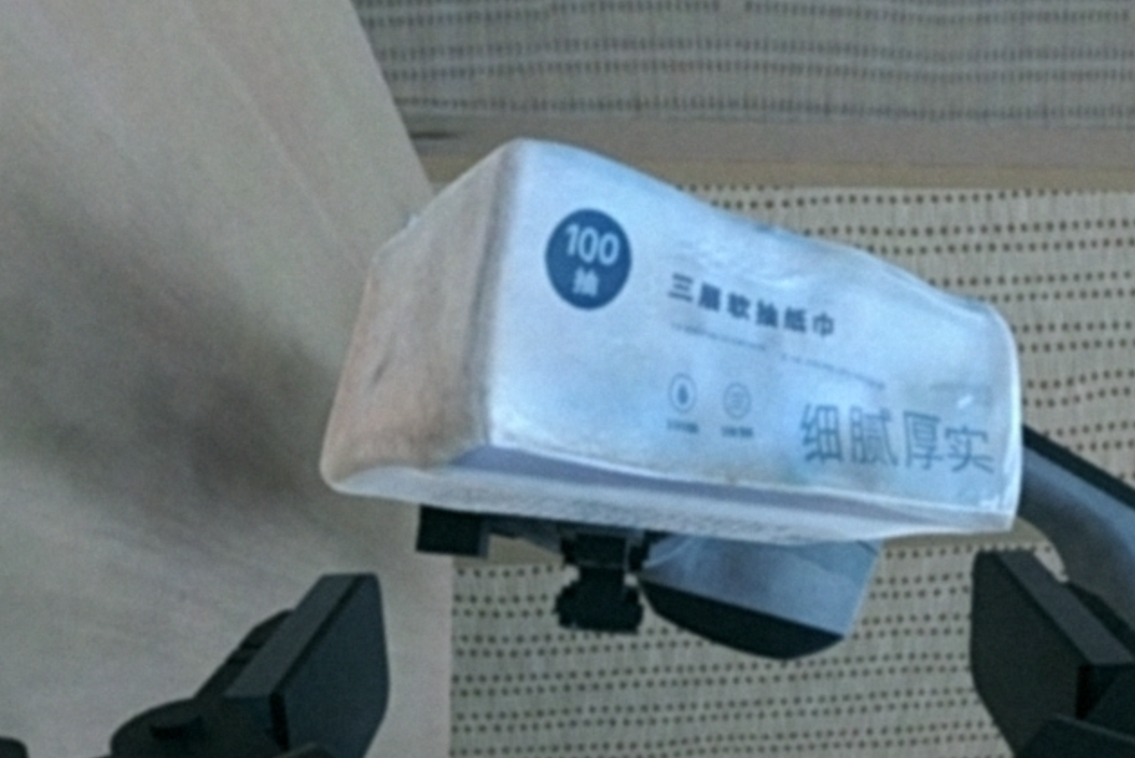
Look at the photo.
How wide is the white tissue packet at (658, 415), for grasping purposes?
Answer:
0.078 meters
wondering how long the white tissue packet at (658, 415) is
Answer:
0.165 meters
